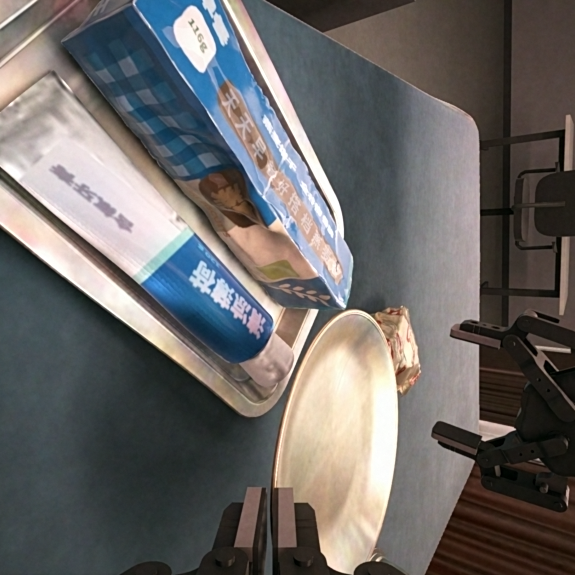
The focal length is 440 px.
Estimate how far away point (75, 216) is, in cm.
17.2
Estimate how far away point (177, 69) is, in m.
0.165
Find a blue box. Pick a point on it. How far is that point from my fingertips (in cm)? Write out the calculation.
Where the fingertips would meet: pixel (269, 524), depth ≈ 14.9 cm
Blue box: pixel (123, 45), depth ≈ 16.5 cm
Ahead = object depth - fingertip depth = 16.5 - 14.9 = 1.6 cm
Right of the fingertips ≈ -5.6 cm
Down from the fingertips ≈ -17.2 cm
Straight-line distance = √(ahead² + right² + down²) = √(1.6² + (-5.6)² + (-17.2)²) = 18.2 cm
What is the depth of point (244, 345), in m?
0.234
